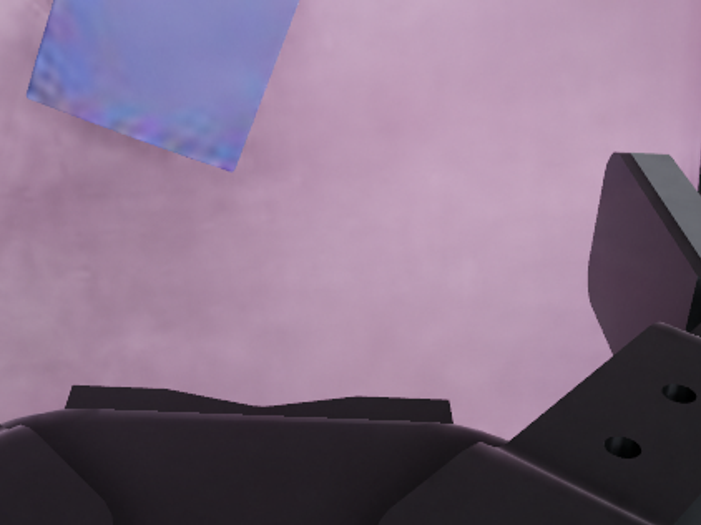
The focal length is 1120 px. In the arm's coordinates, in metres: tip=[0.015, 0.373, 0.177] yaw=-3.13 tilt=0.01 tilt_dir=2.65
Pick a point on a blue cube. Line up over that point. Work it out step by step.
Blue cube: pixel (185, 12)
Going straight down, the gripper lands: above the image
Error right in the image ≈ -0.030 m
Error up in the image ≈ -0.027 m
Image right, in the arm's axes = (cos(yaw), sin(yaw)) = (cos(-3.13), sin(-3.13)) = (-1.000, -0.012)
Image up, in the arm's axes = (-sin(yaw), cos(yaw)) = (0.012, -1.000)
Move = error right × image right + error up × image up = -0.030 × (-1.000, -0.012) + (-0.027) × (0.012, -1.000) = (0.030, 0.027) m
Target = tip + move = (0.015, 0.373) + (0.030, 0.027) = (0.045, 0.400) m
Distance to move = √(0.030² + 0.027²) = 0.040 m
Already lined up (within 0.02 m)? 0.040 ≥ 0.02, so no
